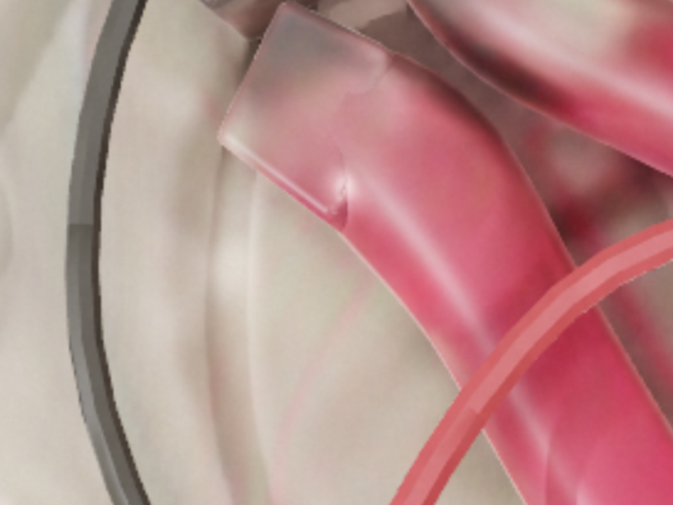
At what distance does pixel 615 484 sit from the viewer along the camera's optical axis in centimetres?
28.7

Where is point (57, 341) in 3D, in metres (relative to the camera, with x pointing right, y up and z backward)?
(-0.029, -0.009, -0.325)

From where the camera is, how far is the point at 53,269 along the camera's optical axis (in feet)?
1.073

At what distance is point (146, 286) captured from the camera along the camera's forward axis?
1.060 feet

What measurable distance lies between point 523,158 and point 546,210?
0.012m

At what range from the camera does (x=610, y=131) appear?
0.298 metres

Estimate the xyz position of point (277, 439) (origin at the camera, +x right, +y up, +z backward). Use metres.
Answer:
(-0.006, -0.019, -0.315)

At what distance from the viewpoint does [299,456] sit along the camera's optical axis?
0.314m

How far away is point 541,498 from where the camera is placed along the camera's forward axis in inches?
11.45

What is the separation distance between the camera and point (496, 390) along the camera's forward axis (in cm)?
27.9

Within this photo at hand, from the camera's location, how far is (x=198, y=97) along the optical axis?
32.6cm

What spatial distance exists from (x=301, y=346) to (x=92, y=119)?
3.2 centimetres

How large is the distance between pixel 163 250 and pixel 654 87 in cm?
5.9

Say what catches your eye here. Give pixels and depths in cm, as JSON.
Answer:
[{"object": "red handled pliers", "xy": [531, 23], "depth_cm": 29.8}]
